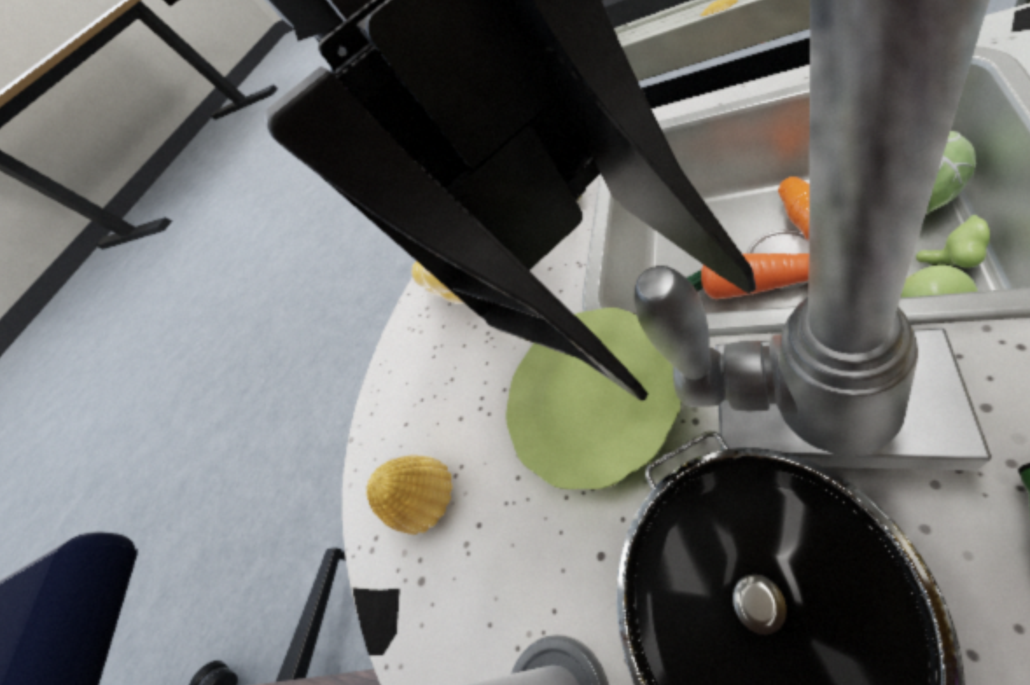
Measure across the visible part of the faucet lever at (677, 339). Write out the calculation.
Real size ≈ 1.8 cm
Edges: (657, 349), (708, 324)
Size in the image = √((708 − 657)² + (349 − 324)²) = 57 px
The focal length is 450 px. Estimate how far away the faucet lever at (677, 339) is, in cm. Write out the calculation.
Distance from the camera = focal length × real size ÷ size in the image = 450 × 1.8 ÷ 57 = 14.2 cm
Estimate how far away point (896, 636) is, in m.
0.128
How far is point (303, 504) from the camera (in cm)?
100.9
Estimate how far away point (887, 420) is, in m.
0.148
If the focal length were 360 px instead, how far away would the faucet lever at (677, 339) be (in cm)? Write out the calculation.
Distance from the camera = focal length × real size ÷ size in the image = 360 × 1.8 ÷ 57 = 11.4 cm
